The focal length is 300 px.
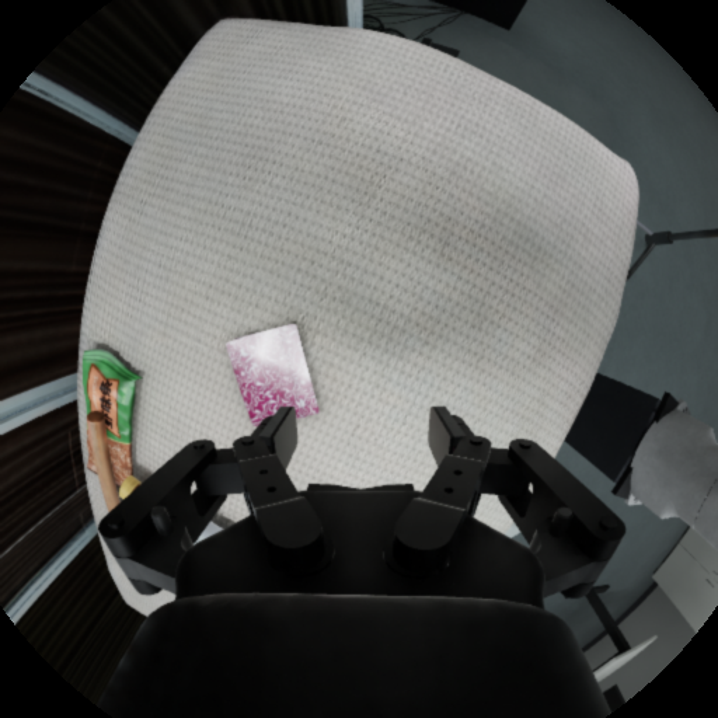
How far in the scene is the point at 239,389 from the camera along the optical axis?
0.281m

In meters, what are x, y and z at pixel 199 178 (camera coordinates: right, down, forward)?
(-0.161, -0.182, 0.235)

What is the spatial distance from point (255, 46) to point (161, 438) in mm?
476

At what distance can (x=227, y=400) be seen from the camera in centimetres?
28.4

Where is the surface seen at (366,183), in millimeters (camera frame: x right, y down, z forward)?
(7, -159, 239)

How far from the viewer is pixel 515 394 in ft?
0.900

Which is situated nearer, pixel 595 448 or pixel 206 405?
pixel 206 405

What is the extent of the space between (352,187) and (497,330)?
18.8cm

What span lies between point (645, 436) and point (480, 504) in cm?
27.5

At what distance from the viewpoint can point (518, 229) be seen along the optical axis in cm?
24.1

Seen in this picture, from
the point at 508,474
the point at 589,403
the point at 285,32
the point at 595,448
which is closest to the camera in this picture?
the point at 508,474

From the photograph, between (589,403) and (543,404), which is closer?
(543,404)

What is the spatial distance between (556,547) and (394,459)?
24.4 cm

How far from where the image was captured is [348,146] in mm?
230

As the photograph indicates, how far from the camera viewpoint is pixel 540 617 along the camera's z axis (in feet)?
0.066

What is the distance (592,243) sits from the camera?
0.782 ft

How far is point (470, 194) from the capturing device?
9.30 inches
